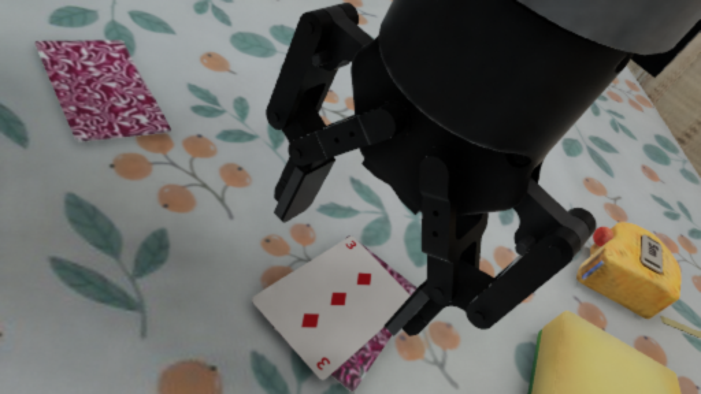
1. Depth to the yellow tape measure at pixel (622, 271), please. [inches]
Approx. 16.9 in
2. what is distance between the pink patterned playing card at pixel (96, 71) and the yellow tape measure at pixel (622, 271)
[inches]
Approx. 15.0 in
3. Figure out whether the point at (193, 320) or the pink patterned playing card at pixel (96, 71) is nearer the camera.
The point at (193, 320)
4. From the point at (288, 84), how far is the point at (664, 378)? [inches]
Approx. 11.7 in
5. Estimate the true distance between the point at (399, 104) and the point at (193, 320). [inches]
Approx. 6.2 in
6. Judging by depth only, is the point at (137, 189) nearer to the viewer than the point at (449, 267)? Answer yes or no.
No
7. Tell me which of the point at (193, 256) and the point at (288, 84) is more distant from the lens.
The point at (193, 256)
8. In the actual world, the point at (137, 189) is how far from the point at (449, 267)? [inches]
Approx. 7.6 in
